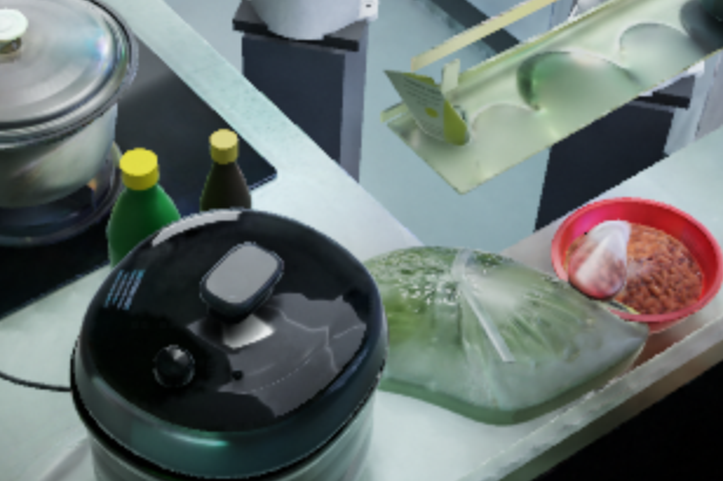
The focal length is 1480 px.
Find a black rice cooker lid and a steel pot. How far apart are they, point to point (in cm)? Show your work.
Black rice cooker lid: at (228, 390), depth ≈ 128.3 cm
Steel pot: at (31, 165), depth ≈ 161.7 cm
Offset across the image ≈ 33.2 cm
Depth offset = 161.7 − 128.3 = 33.4 cm
Total distance = √(offset across the image² + depth offset²) = √(33.2² + 33.4²) = 47.1 cm
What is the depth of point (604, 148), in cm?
190.4
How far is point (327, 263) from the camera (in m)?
1.381
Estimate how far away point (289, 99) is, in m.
2.004
